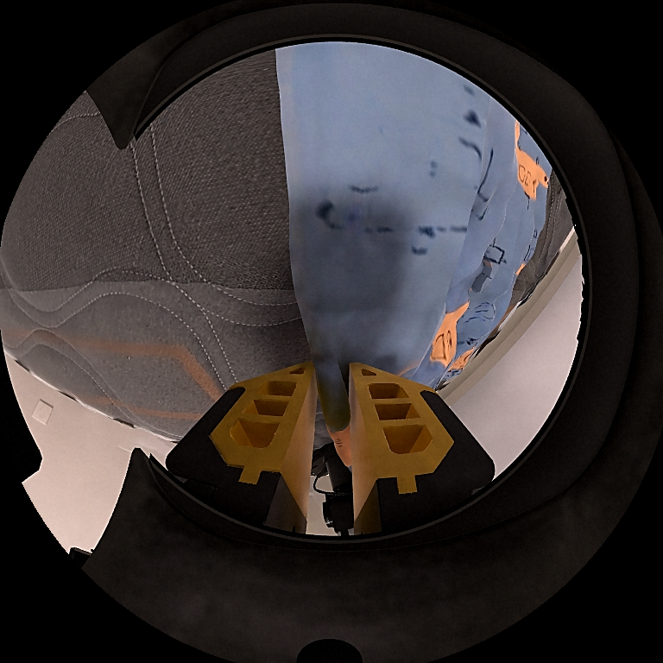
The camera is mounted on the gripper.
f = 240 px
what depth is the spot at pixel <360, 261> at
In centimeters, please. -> 7.4
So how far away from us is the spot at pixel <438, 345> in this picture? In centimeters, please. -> 15.7
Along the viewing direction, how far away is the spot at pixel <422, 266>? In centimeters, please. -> 7.8
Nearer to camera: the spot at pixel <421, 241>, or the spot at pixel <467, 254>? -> spot at pixel <421, 241>
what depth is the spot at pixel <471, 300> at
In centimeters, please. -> 21.2
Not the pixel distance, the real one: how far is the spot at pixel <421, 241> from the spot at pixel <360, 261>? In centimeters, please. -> 2.3
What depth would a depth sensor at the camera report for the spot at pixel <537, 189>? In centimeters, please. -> 15.1
